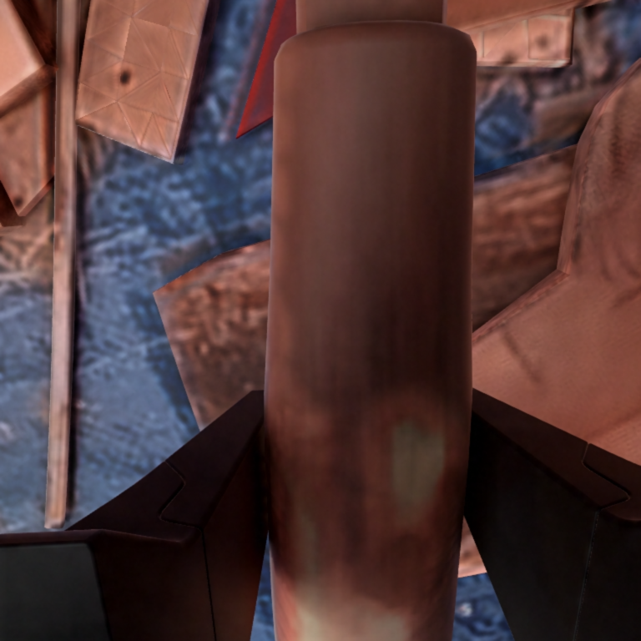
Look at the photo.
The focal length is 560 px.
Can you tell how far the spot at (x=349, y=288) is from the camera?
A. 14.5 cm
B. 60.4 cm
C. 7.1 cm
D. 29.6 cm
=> C
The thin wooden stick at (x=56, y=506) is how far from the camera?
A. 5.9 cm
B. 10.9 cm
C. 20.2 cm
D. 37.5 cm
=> C
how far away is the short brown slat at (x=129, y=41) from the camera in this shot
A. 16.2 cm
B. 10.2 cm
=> A
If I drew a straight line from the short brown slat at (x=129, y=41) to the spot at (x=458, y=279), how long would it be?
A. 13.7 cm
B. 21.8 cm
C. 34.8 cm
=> A
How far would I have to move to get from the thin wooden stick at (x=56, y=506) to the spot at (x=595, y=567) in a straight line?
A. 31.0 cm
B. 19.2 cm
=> B
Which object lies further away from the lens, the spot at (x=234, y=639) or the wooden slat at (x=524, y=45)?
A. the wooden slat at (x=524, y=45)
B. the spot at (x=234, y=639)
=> A
